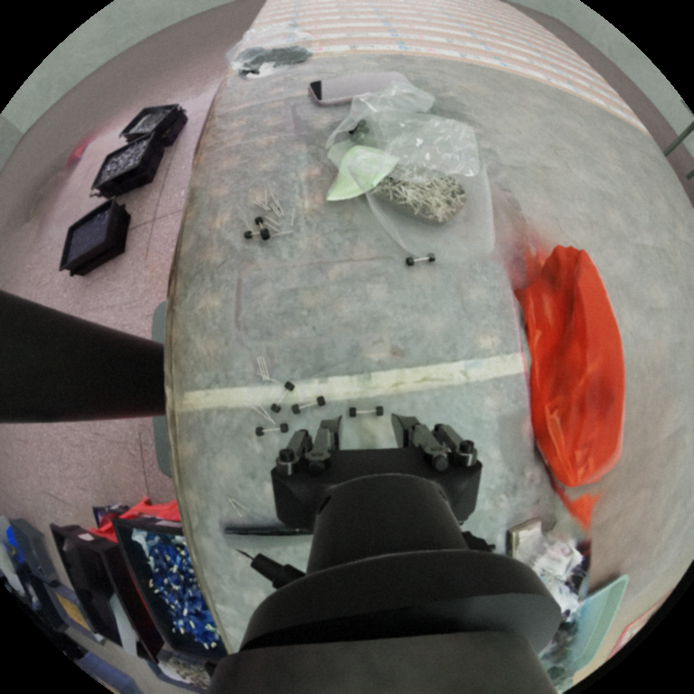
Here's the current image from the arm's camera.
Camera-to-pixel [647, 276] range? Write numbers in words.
Two hundred sixty-eight millimetres.
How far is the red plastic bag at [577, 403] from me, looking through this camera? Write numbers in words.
Two hundred one millimetres.
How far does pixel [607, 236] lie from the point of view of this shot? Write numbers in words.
Two hundred seventy-eight millimetres.
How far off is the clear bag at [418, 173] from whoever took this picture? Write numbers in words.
One hundred eighty-four millimetres.
